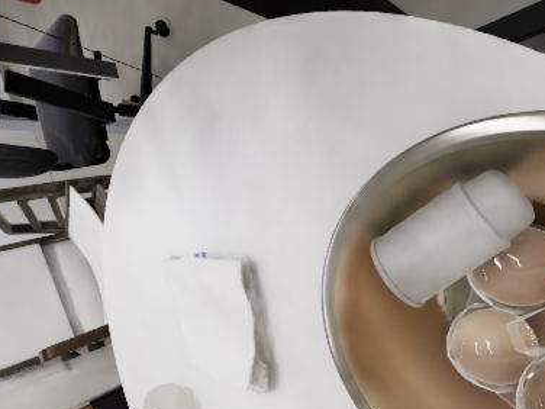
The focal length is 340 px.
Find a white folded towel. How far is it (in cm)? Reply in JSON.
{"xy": [222, 293], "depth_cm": 35.9}
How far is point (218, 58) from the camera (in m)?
0.32
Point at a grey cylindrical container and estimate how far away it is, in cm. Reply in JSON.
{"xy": [494, 206], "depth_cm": 14.4}
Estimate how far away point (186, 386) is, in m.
0.52
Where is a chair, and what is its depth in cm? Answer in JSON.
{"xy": [15, 277], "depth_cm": 126.6}
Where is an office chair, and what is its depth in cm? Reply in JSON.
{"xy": [70, 139], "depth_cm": 121.5}
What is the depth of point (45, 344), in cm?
124.6
